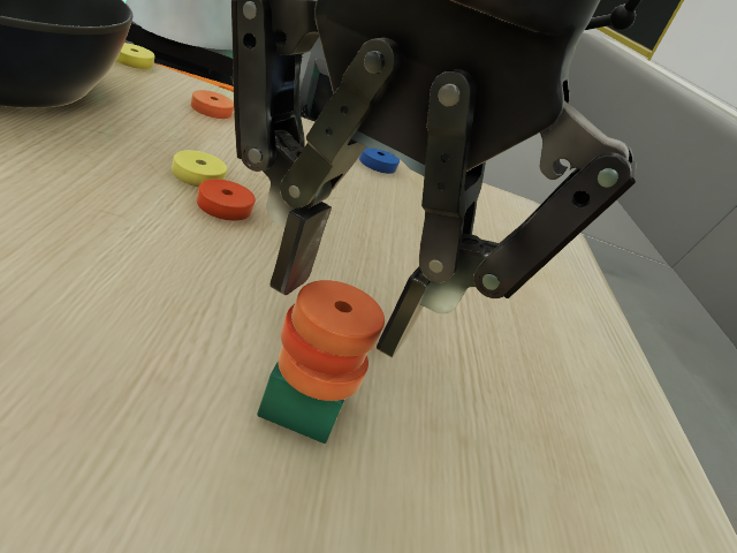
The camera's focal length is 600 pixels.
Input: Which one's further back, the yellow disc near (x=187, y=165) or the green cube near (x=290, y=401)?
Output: The yellow disc.
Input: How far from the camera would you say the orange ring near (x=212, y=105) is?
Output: Around 20 inches.
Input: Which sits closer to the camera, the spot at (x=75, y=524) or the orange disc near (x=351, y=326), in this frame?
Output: The spot at (x=75, y=524).
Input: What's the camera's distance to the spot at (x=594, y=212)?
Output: Around 7 inches.
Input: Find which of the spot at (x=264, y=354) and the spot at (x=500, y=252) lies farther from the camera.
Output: The spot at (x=264, y=354).
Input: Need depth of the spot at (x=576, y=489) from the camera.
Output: Around 11 inches.
